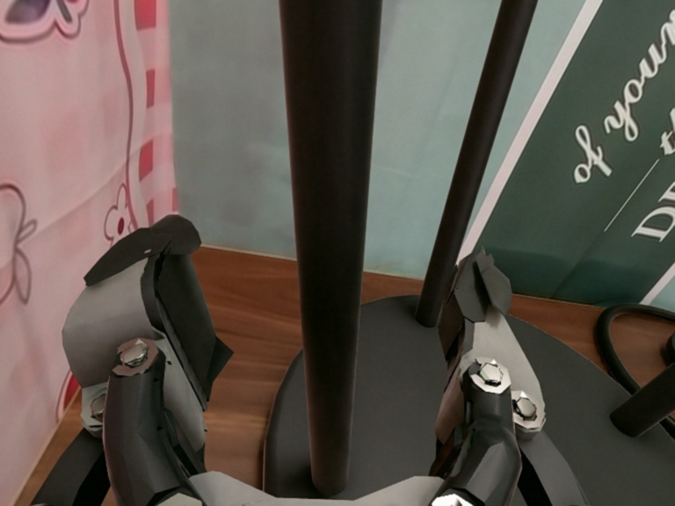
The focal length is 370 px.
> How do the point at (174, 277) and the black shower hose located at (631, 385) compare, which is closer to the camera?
The point at (174, 277).
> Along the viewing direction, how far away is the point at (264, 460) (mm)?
Approximately 231 millimetres.
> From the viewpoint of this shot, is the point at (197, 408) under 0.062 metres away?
No.
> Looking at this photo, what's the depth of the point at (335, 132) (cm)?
Approximately 8.5 centimetres.
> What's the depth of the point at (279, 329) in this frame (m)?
Approximately 0.352 metres.
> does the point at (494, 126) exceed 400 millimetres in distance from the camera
No.
